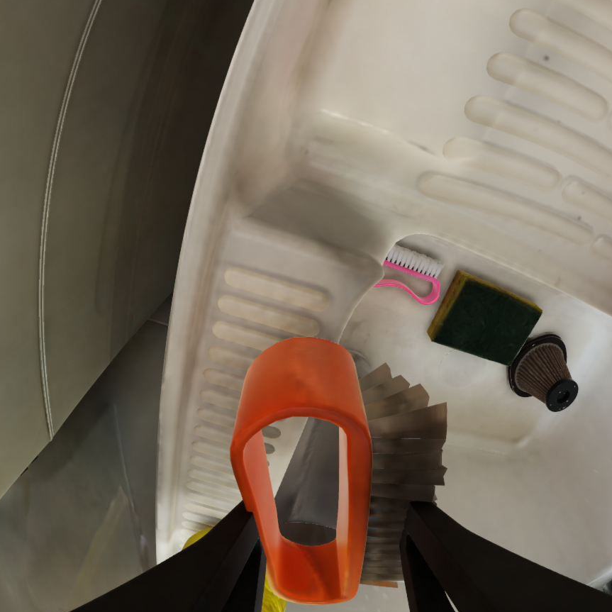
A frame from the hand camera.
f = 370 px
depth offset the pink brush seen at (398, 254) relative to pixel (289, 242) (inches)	9.2
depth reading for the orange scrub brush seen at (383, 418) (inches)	2.9
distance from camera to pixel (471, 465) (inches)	17.3
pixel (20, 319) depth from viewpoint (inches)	6.7
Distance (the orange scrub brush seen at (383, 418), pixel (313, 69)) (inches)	5.9
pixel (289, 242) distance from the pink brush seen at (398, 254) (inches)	9.9
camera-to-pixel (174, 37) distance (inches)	8.3
